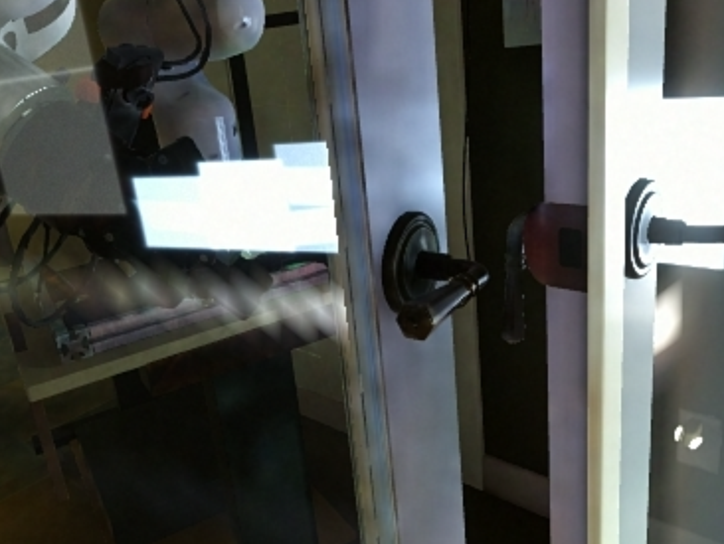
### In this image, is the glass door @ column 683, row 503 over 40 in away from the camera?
No.

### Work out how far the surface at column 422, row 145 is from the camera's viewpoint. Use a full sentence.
Measured from the camera, the surface at column 422, row 145 is 17.3 in away.

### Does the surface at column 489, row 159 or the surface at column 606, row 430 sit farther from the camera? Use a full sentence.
Measured from the camera, the farther of the surface at column 489, row 159 and the surface at column 606, row 430 is the surface at column 489, row 159.

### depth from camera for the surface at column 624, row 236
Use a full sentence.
The distance between the lens and the surface at column 624, row 236 is 17.0 in.

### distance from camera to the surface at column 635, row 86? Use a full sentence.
The depth of the surface at column 635, row 86 is 17.1 in.

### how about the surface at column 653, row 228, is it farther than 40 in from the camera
No.

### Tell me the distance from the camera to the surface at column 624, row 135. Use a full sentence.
Looking through the camera, the surface at column 624, row 135 is about 16.1 in away.

